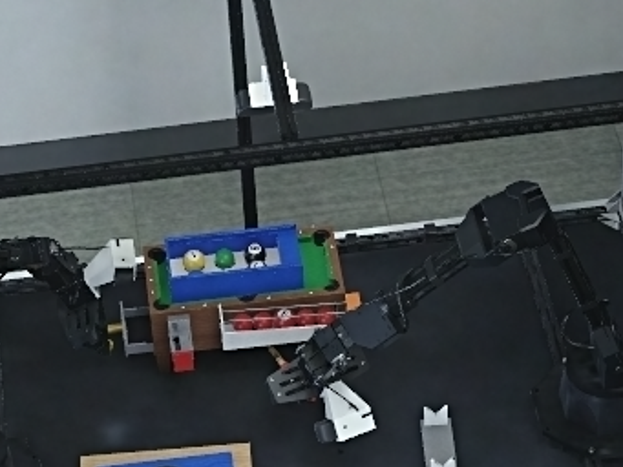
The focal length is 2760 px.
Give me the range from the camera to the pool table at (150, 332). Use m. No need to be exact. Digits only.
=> 4.1
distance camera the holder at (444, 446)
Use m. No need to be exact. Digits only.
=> 4.0
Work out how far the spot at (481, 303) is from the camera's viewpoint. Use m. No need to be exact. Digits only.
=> 4.2
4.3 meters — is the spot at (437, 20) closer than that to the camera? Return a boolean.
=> false
